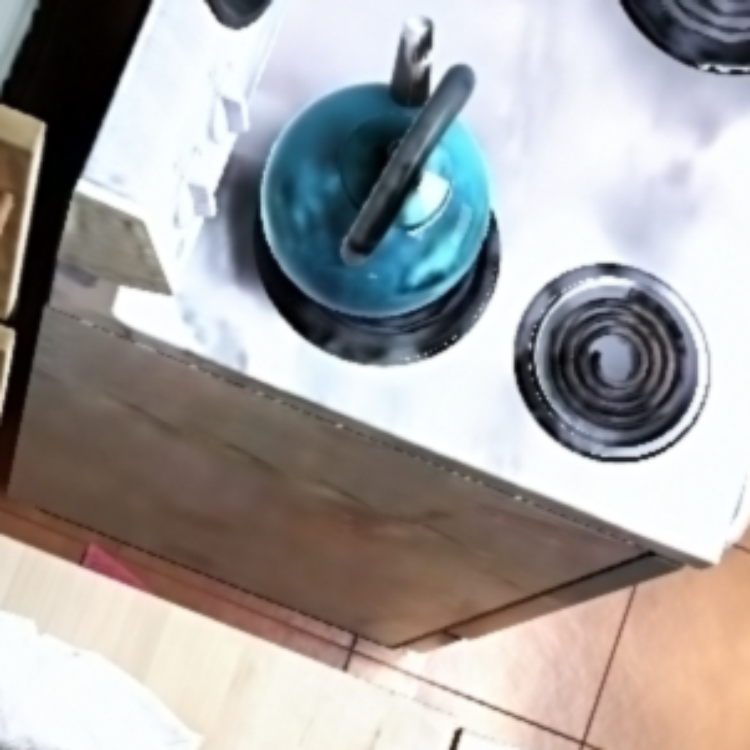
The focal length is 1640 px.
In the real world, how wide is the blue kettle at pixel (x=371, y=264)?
0.6 ft.
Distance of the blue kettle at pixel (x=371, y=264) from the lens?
4.4 ft.
